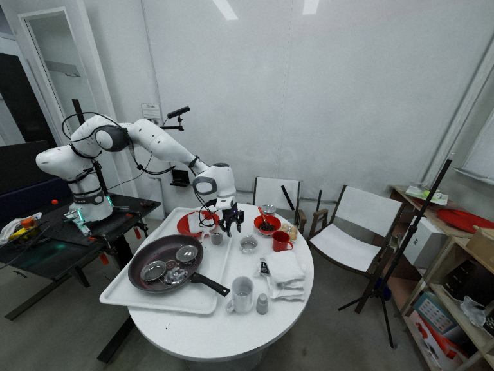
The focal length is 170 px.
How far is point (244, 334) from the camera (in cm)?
58.3
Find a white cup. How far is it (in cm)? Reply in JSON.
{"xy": [244, 302], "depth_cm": 61.0}
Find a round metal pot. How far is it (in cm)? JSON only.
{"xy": [247, 243], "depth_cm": 96.1}
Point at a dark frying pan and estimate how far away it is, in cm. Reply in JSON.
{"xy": [172, 243], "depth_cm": 92.3}
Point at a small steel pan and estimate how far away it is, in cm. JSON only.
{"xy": [151, 268], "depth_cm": 79.7}
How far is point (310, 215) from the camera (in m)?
1.86
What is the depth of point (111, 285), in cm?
69.9
